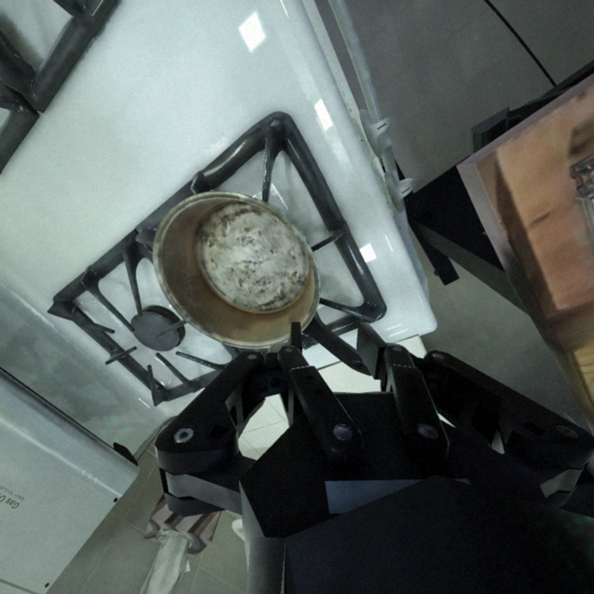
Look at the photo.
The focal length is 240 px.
Going straight from the metal pot at <206, 244> to the tissue at <170, 568> covers 521mm.
The distance between the lens and the stove knob at <393, 184> is 284mm.
In camera coordinates, the metal pot at <206, 244> has a depth of 271mm.
The burner grate at <99, 271> is at a depth of 341mm.
When point <186, 446> and point <397, 157> are compared by distance to the camera, the closer is point <186, 446>.
Looking at the tissue at <170, 568> and point <143, 46>, the camera sits closer to point <143, 46>.
The estimated distance from point <293, 269> to the burner grate at <99, 271> is 289mm.
